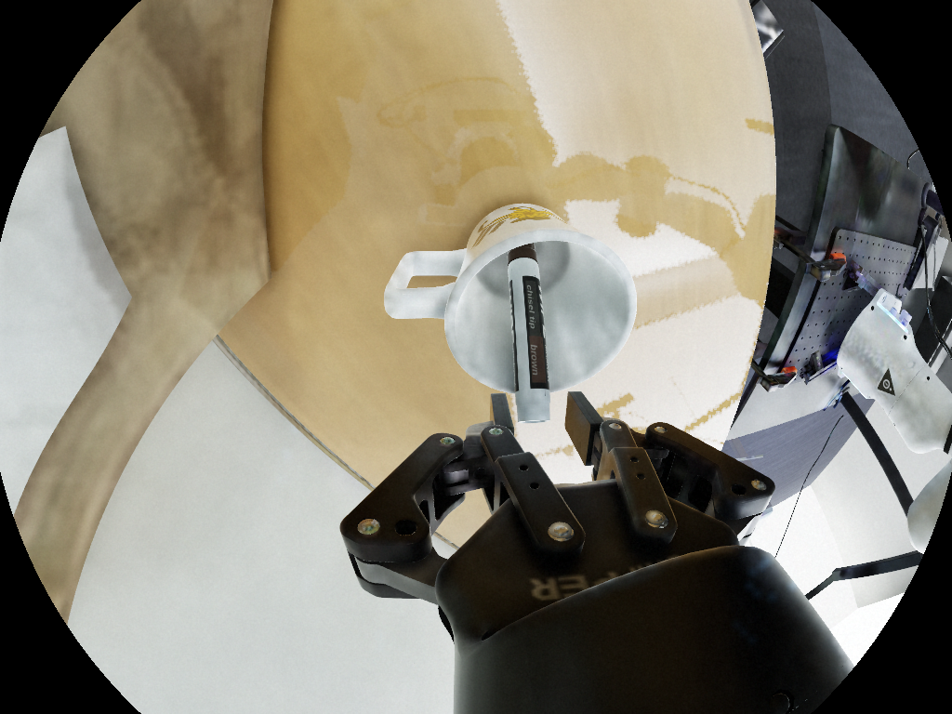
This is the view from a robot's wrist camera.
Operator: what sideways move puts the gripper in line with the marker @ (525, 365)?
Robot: left 0.2 inches
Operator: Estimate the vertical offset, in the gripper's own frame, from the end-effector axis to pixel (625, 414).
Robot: down 3.5 inches
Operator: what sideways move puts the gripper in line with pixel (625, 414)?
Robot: right 5.5 inches
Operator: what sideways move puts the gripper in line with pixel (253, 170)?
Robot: left 6.8 inches
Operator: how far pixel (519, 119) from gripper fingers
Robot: ~6.7 inches
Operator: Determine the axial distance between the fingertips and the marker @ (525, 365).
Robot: ~0.2 inches
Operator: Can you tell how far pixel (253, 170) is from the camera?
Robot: ~6.2 inches
